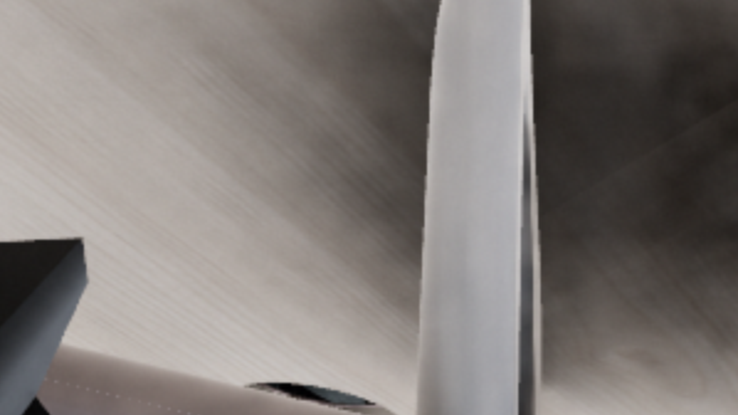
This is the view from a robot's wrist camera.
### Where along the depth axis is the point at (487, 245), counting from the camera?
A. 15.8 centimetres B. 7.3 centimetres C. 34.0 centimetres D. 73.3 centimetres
A. 15.8 centimetres

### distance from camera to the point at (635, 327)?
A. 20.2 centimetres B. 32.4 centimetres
B. 32.4 centimetres

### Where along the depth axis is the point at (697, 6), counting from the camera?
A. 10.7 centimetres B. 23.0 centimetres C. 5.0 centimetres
B. 23.0 centimetres

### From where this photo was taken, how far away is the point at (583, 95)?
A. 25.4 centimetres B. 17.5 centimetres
A. 25.4 centimetres

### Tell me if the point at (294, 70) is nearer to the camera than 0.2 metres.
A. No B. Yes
A. No

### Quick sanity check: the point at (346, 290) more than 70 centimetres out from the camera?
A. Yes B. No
B. No

